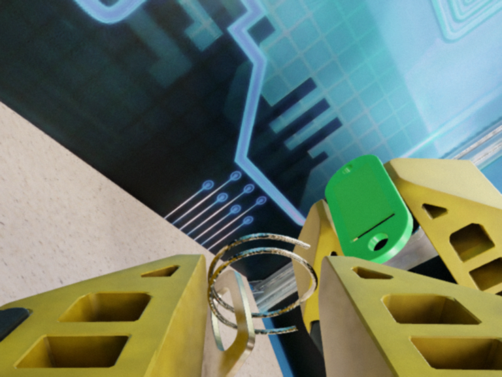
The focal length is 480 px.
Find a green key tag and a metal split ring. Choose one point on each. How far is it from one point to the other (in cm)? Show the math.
Green key tag: at (366, 185), depth ≈ 14.6 cm
Metal split ring: at (261, 250), depth ≈ 8.5 cm
Offset across the image ≈ 3.5 cm
Depth offset = 14.6 - 8.5 = 6.1 cm
Distance = √(offset across the image² + depth offset²) = √(3.5² + 6.1²) = 7.0 cm
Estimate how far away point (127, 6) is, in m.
0.511
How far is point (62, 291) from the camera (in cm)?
7.1
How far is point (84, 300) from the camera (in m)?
0.070
